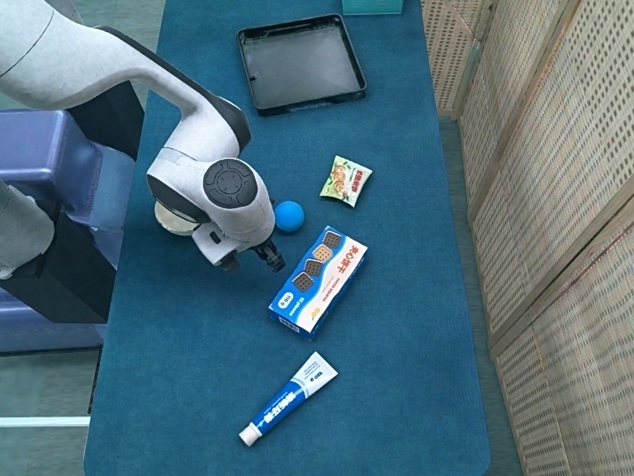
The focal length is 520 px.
Along the depth axis, the snack bag @ column 343, row 177 lies beyond the toothpaste tube @ column 303, row 389 by 19.7 cm.
In this image, the depth of the black tray @ column 319, row 49 is roughly 137.8 cm.
Seen from the camera, the spot at pixel column 602, row 309 lies at a depth of 101.1 cm.
From the look of it, the spot at pixel column 55, row 315 is 134.6 cm from the camera.
The image puts the spot at pixel column 231, row 384 at a depth of 98.4 cm.
